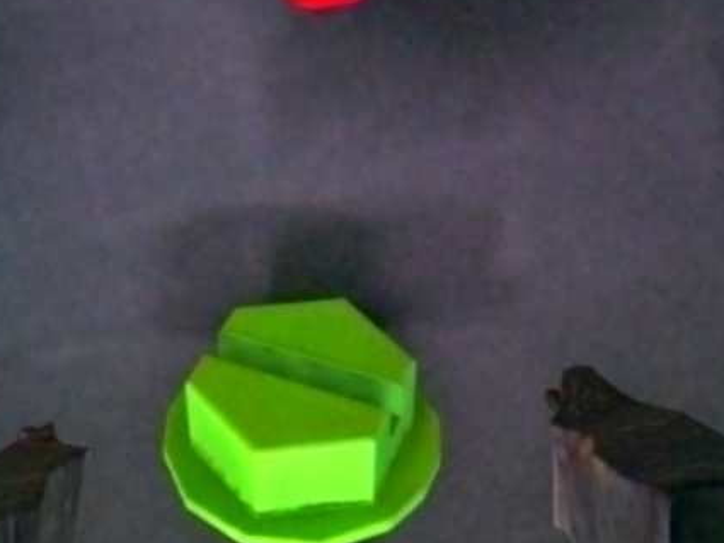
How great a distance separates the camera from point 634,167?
184 millimetres

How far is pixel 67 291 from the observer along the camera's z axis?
0.607ft

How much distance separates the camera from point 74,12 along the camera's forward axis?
0.551 ft

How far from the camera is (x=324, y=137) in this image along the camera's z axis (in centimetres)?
17.8

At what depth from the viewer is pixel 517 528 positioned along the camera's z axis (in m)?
0.209

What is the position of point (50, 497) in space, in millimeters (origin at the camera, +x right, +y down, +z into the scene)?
(-28, 20, 128)

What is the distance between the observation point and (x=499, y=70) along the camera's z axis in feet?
0.579

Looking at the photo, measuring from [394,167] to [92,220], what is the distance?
39 mm

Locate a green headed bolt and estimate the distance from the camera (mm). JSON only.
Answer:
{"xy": [252, 458], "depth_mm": 161}

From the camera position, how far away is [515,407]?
0.199m

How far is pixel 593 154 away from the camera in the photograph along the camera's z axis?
7.19 inches

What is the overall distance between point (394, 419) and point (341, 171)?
0.106ft

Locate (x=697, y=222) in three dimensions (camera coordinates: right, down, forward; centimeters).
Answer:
(4.4, -0.6, 18.9)

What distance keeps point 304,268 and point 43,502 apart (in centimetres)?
6.9

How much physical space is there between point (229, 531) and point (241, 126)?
49 mm
